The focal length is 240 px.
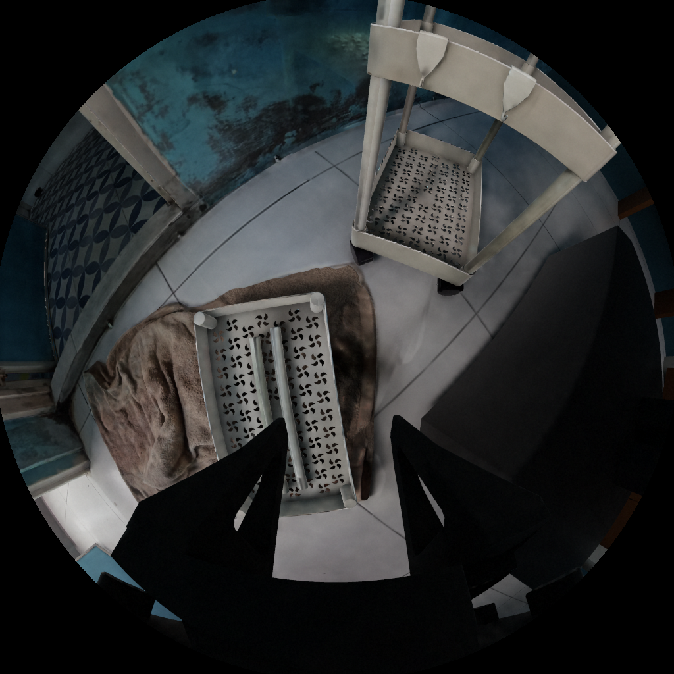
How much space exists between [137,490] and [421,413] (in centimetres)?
63.1

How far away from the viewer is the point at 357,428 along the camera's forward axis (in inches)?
13.57

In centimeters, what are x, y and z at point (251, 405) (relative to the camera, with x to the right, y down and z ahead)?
(-12.8, 10.2, 33.0)

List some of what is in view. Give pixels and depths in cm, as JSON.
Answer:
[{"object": "white perforated shelf", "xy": [206, 357], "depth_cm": 31.3}]

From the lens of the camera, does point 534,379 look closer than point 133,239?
Yes

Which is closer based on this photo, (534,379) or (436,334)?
(534,379)

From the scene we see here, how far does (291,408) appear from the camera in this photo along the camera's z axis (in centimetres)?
32.2

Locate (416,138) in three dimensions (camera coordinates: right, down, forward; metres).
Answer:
(0.170, -0.421, 0.359)

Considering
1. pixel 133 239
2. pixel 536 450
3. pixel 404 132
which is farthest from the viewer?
pixel 404 132

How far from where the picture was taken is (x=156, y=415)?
32.0 cm

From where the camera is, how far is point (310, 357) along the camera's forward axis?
34.4cm

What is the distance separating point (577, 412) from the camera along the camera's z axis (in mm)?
136

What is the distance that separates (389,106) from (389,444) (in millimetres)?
768

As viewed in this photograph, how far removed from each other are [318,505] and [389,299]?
1.151 ft

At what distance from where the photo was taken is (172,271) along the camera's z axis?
36.5 centimetres

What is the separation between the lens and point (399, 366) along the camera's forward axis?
375 millimetres

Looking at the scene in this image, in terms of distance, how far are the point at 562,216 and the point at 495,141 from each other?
1.022 feet

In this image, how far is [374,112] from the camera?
0.12 meters
